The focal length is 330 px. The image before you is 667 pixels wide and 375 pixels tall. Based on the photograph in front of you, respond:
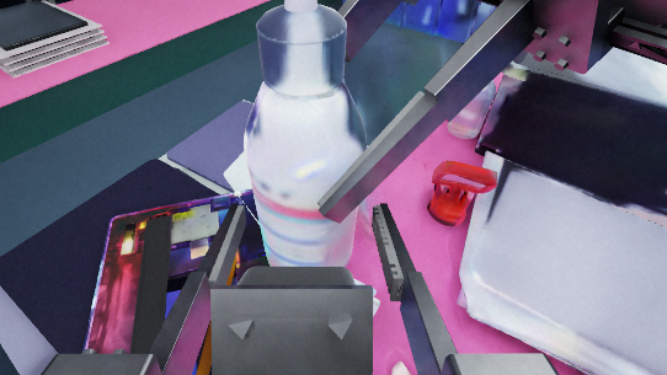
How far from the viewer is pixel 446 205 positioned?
40.6 centimetres

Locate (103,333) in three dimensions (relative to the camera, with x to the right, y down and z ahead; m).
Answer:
(-0.163, 0.104, 0.231)

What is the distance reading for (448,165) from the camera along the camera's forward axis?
384mm

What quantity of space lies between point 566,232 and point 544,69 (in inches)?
7.45

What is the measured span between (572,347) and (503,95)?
11.21 inches

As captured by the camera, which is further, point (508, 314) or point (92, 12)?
point (92, 12)

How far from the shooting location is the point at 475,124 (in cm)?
50.5

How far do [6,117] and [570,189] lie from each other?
33.78 inches

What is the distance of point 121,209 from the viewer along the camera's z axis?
1.032 ft

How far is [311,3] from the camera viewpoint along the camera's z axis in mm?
95

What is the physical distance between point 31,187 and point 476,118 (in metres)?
0.626

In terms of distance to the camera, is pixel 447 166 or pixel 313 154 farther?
pixel 447 166

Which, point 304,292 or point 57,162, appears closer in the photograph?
point 304,292

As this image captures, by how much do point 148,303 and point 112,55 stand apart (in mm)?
676

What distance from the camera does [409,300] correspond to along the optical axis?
121mm

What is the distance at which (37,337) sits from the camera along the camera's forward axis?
9.50 inches

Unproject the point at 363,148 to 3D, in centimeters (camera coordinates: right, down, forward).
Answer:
(1.1, -1.5, 12.8)

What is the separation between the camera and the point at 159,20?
0.838m

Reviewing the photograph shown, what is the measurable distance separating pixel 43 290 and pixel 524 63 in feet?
1.764

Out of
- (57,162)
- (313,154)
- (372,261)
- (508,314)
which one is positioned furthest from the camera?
(57,162)

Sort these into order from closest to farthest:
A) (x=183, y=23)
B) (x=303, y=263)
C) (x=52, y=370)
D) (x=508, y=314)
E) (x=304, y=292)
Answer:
(x=304, y=292)
(x=52, y=370)
(x=303, y=263)
(x=508, y=314)
(x=183, y=23)

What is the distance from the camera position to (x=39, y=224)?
0.390m

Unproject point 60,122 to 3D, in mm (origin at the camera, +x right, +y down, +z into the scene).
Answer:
(-455, -109, 534)
